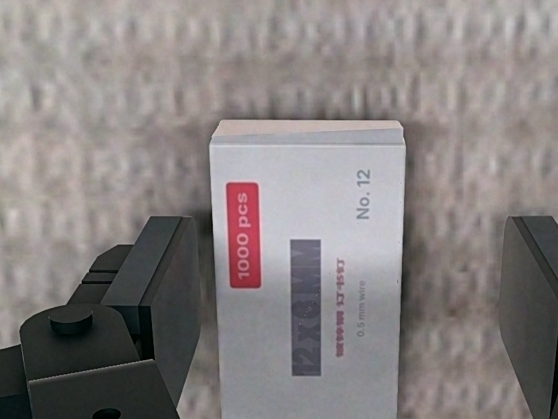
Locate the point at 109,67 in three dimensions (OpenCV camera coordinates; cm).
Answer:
(-2.8, -2.3, 15.7)

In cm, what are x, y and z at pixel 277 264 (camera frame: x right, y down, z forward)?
(0.0, 0.9, 14.8)

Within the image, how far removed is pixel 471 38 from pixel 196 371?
3.10 inches

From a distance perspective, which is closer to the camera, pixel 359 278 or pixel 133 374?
pixel 133 374

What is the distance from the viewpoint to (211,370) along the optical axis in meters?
0.17

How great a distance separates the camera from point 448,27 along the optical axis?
151 millimetres

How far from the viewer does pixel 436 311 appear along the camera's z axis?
0.17 m

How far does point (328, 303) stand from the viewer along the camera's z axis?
0.15 m

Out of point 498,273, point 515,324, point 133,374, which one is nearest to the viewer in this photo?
point 133,374

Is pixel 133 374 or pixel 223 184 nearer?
pixel 133 374

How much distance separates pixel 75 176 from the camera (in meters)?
0.16

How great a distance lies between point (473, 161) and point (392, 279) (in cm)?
2.7

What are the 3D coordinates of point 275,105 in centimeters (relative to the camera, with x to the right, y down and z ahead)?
(-0.1, -1.7, 15.7)

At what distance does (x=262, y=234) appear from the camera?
0.15 m

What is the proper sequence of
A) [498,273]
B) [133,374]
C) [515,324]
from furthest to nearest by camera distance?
[498,273] > [515,324] > [133,374]

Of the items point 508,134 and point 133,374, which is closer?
point 133,374

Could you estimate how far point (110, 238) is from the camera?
0.547 feet

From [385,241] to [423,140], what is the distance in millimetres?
22

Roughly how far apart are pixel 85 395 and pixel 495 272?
0.10 m

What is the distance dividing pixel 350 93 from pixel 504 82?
0.084ft

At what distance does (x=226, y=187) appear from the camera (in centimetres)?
14.4

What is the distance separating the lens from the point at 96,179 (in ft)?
0.54

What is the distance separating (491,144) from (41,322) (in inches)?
3.25
